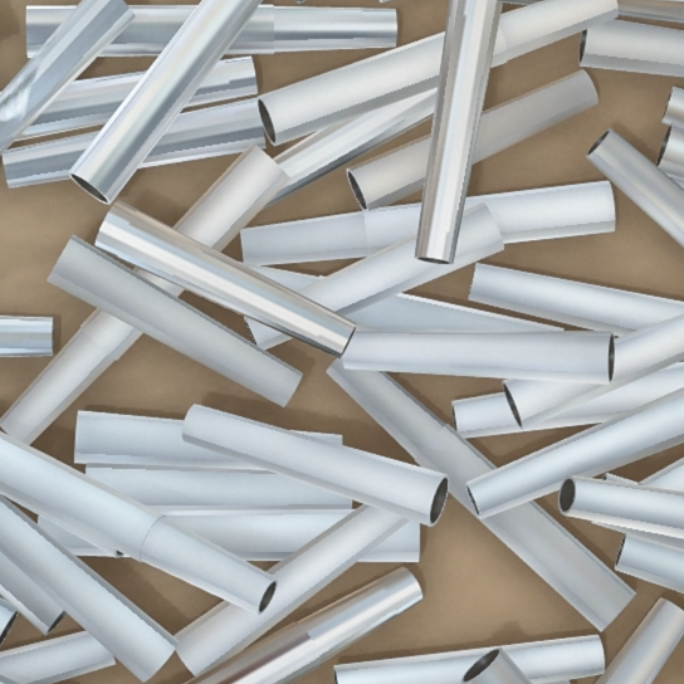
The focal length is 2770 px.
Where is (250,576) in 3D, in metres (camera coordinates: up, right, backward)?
(-0.035, -0.014, -0.412)

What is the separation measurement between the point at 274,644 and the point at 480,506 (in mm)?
38

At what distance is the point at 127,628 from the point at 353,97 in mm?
90

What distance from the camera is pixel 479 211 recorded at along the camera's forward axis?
1.432 ft

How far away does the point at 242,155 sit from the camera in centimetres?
43.7

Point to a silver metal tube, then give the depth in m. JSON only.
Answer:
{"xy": [553, 369], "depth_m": 0.427}

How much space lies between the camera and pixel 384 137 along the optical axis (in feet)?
1.468

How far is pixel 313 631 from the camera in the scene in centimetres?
42.9

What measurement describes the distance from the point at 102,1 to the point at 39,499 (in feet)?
0.264

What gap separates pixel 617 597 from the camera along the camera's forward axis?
43.4 centimetres

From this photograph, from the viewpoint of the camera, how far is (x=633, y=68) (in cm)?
45.1

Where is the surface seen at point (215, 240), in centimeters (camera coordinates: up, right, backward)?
(1.6, -2.0, -43.6)

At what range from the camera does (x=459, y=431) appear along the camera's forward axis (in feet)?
1.443

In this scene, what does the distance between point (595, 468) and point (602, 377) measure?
0.015 m

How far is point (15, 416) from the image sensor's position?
436 mm
